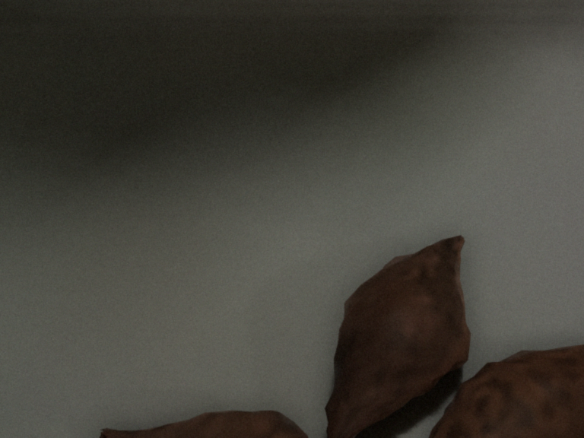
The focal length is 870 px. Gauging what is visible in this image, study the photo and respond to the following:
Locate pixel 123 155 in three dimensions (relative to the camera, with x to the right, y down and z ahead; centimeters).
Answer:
(-4.3, -1.6, 22.3)

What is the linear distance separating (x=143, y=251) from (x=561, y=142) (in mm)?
104

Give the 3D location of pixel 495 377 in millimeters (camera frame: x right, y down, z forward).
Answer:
(36, 28, 150)

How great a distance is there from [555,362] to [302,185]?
80mm

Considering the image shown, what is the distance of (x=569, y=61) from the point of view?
0.230m

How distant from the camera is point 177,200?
0.691ft

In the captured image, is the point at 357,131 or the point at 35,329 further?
the point at 357,131

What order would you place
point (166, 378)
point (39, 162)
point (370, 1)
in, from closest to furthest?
point (166, 378) < point (39, 162) < point (370, 1)

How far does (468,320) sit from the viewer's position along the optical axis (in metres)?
0.179

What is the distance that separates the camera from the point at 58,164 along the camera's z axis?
223 millimetres

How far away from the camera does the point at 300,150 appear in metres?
0.218

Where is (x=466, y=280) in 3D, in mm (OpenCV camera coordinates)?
(38, 13, 186)

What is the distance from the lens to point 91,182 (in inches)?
8.57

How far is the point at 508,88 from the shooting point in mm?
226

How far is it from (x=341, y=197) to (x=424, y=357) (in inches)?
2.42

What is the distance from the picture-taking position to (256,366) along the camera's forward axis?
0.177m

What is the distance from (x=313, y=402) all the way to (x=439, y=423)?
0.097 ft

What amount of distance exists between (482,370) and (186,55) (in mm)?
136

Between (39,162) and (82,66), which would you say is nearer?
(39,162)

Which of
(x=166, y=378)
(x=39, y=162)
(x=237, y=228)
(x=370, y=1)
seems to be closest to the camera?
(x=166, y=378)

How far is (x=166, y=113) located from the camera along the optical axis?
233mm

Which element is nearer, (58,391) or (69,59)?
(58,391)

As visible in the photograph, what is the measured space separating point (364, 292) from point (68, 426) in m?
0.064
